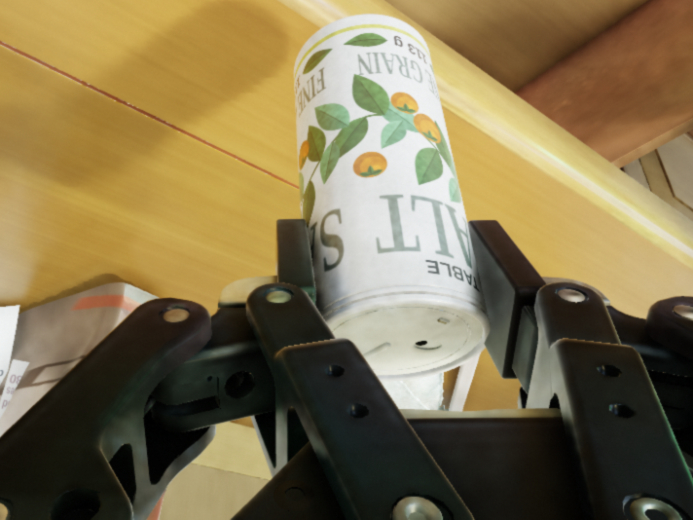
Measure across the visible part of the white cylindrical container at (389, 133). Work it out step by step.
Actual size: about 9.8 cm
Edges: (336, 20), (417, 378)
Size in the image = sqrt((417 - 336)^2 + (378 - 20)^2) = 367 px
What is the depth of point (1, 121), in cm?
29.6
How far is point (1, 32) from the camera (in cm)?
25.6
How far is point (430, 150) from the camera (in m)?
0.163
